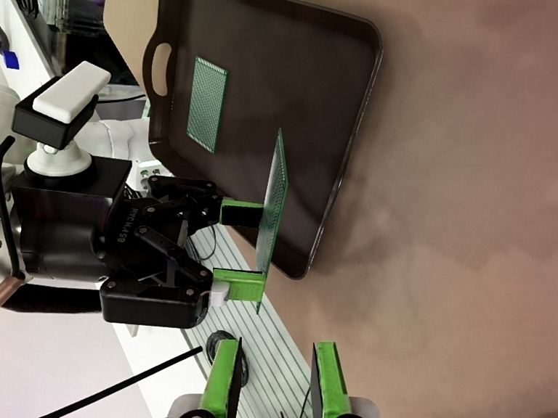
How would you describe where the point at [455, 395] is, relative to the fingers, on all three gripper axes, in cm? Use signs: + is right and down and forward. 16.2, 16.3, 16.4
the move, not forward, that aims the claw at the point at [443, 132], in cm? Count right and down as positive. 13.7, -7.3
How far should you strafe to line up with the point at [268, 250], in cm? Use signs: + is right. -0.8
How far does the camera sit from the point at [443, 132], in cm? 32.0
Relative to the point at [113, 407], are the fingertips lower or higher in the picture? higher
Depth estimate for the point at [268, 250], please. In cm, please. 26.6
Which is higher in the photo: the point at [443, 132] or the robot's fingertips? the point at [443, 132]
